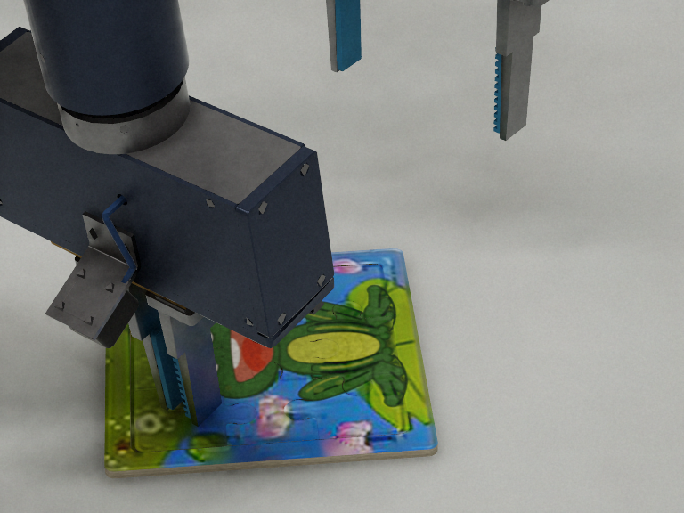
Operator: Which sits closer to the camera, the spot at pixel (x=528, y=232) or the spot at pixel (x=276, y=32), in this frame?
Robot: spot at pixel (x=528, y=232)
Operator: Of the spot at pixel (x=119, y=20) and the frog puzzle board @ (x=394, y=446), which has the smaller depth?
Robot: spot at pixel (x=119, y=20)
Operator: Which is nearer to the camera, would you say: the spot at pixel (x=81, y=395) or the spot at pixel (x=625, y=65)?
Robot: spot at pixel (x=81, y=395)
Operator: The spot at pixel (x=307, y=449) or the spot at pixel (x=488, y=197): which one is nearer the camera?
Robot: spot at pixel (x=307, y=449)
